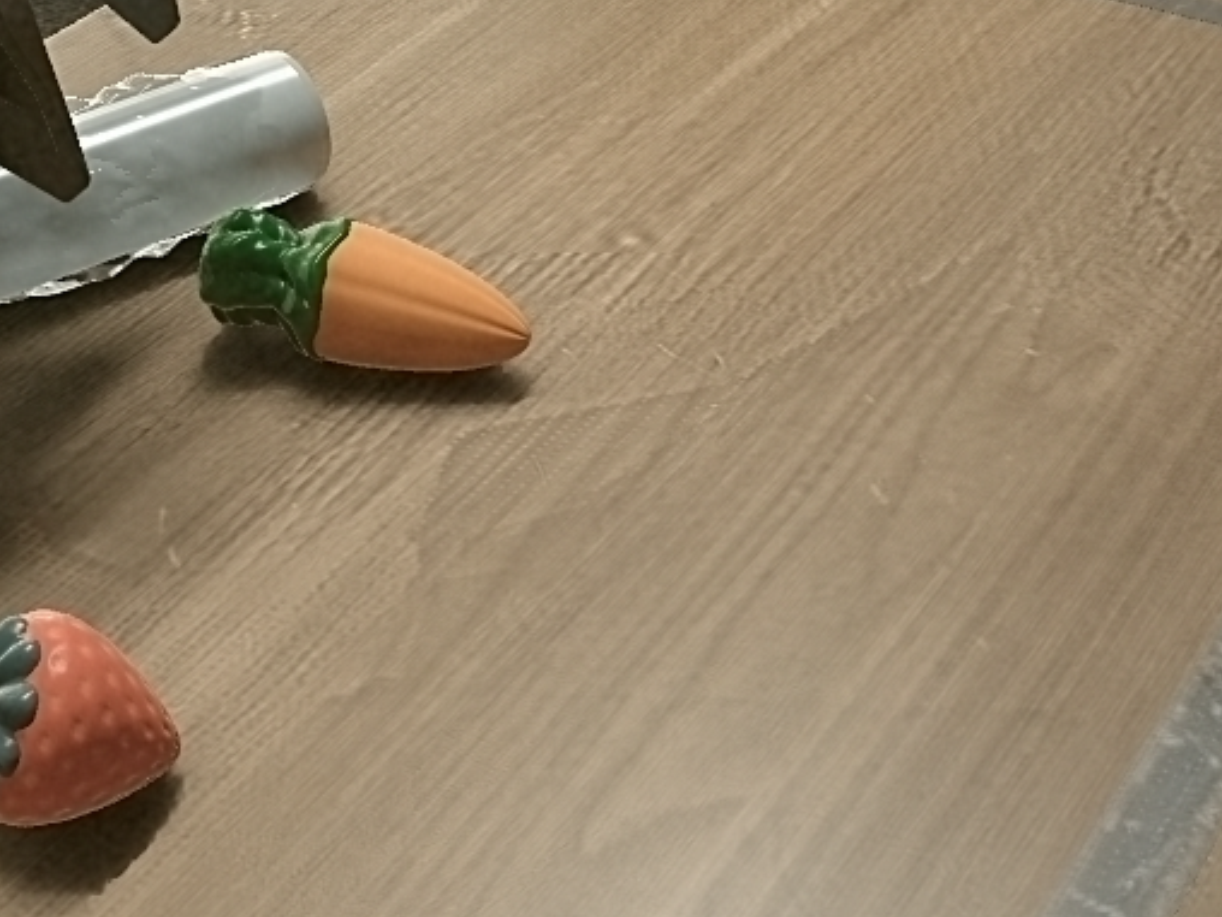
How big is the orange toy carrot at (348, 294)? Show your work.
Real span ≈ 9.0 cm
Edges: (207, 240), (514, 358)
Apparent span = √((514 − 207)² + (358 − 240)²) = 329 px
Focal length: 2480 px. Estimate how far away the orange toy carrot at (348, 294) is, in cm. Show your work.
Depth = focal length × real span ÷ apparent span = 2480 × 9.0 ÷ 329 = 67.8 cm
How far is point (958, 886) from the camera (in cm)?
52.4
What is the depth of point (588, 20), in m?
0.865
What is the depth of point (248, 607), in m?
0.606
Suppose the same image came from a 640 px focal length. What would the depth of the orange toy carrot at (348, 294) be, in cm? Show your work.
Depth = focal length × real span ÷ apparent span = 640 × 9.0 ÷ 329 = 17.5 cm
